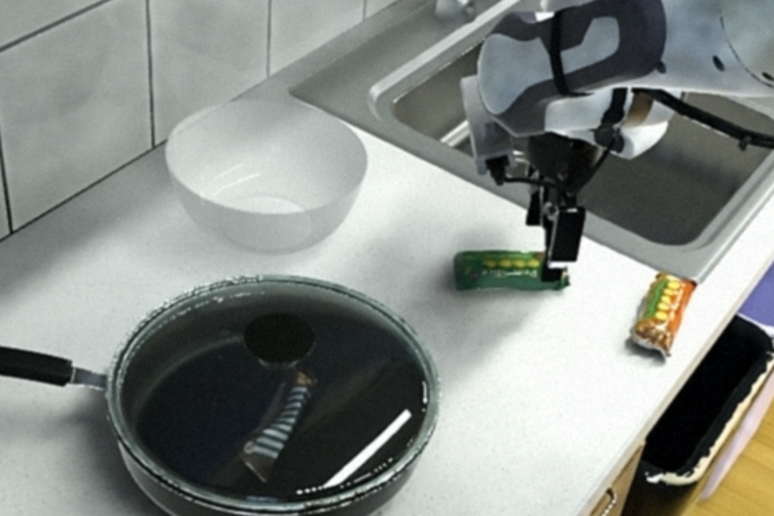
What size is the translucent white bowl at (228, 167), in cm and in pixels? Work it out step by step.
True size ≈ 20.4 cm
Edge pixels: (166, 160), (358, 192)
Size in pixels = √((358 − 166)² + (192 − 160)²) = 195 px
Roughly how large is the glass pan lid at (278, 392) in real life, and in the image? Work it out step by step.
True size ≈ 27.5 cm
Edge pixels: (106, 392), (439, 392)
Size in pixels = 439 − 106 = 333 px
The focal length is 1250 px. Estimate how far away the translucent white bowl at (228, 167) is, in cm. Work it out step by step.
Distance from the camera = focal length × true size / size in pixels = 1250 × 20.4 / 195 = 130.8 cm
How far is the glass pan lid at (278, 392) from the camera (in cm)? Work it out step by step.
Distance from the camera = focal length × true size / size in pixels = 1250 × 27.5 / 333 = 103.2 cm
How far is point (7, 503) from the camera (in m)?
1.001
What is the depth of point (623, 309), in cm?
130.4
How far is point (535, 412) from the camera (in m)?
1.171
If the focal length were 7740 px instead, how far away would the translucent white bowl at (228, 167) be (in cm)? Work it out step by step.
Distance from the camera = focal length × true size / size in pixels = 7740 × 20.4 / 195 = 809.7 cm
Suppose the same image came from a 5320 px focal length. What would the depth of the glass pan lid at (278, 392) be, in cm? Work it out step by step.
Distance from the camera = focal length × true size / size in pixels = 5320 × 27.5 / 333 = 439.3 cm
